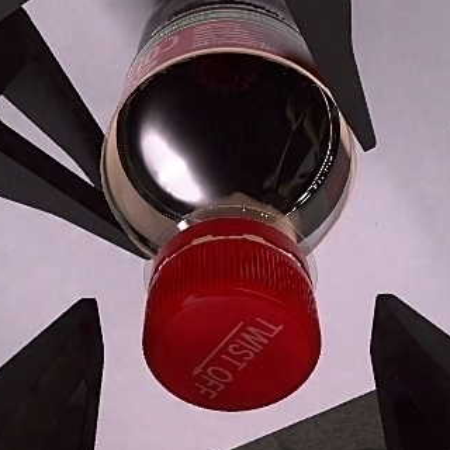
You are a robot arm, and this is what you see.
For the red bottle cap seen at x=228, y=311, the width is 2.8 cm.
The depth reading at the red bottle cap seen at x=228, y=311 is 9.8 cm.
